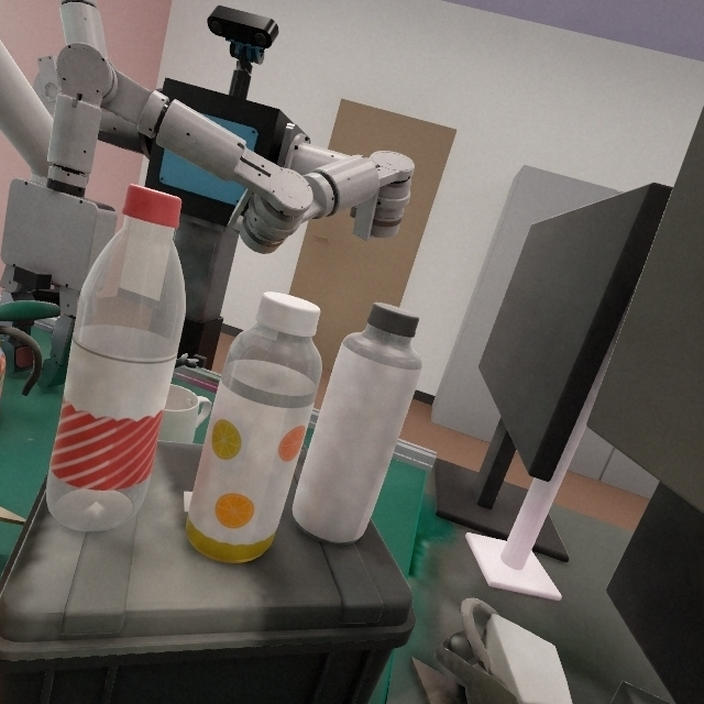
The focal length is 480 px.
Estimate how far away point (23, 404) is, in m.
0.677
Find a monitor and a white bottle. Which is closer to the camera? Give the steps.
Monitor: pixel (565, 331), depth ≈ 53.7 cm
White bottle: pixel (325, 496), depth ≈ 36.5 cm
Compare the depths: 36.5 < 53.7
Closer to the camera: white bottle
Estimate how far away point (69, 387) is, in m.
0.291
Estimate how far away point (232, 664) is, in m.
0.306
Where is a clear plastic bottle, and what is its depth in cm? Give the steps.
Location: (118, 383)
Opposite edges: (87, 531), (149, 222)
Apparent size = sqrt((149 - 87)^2 + (531 - 222)^2) = 315 px
Real size ≈ 19.9 cm
Depth = focal length * real size / apparent size = 480 * 19.9 / 315 = 30.3 cm
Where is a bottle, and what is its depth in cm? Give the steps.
Location: (277, 415)
Opposite edges: (220, 560), (283, 332)
Apparent size = sqrt((283 - 220)^2 + (560 - 332)^2) = 237 px
Real size ≈ 16.0 cm
Depth = focal length * real size / apparent size = 480 * 16.0 / 237 = 32.4 cm
